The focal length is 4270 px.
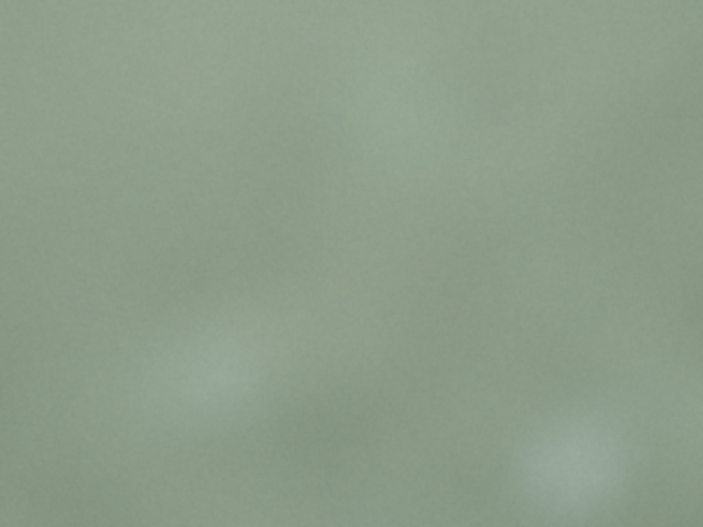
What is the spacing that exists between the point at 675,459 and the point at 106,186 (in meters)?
0.601

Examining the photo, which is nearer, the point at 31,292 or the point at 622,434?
the point at 31,292

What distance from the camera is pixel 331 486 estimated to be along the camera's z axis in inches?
137.39

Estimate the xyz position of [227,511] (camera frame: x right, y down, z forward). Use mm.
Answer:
(-101, 201, 3467)

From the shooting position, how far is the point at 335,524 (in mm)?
3509

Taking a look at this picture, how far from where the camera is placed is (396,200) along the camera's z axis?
3.378 meters

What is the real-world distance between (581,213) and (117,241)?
39.1 cm

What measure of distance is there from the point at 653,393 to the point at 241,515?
14.32 inches

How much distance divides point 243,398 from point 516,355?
0.235m

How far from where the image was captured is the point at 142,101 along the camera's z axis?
10.696 ft

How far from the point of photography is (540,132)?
133.62 inches

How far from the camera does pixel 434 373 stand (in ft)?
11.384

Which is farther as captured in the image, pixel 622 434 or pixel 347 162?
pixel 622 434

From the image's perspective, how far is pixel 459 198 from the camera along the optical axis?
3397 millimetres

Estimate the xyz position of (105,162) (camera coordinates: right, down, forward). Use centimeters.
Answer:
(-18.9, -7.7, 327.4)

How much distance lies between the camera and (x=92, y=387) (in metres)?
3.366

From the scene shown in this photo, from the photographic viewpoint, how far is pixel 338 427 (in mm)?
3463

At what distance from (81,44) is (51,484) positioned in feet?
1.266

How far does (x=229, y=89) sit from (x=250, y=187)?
0.296 feet

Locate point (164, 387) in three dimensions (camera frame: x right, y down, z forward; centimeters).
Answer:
(-14.8, 9.8, 338.8)
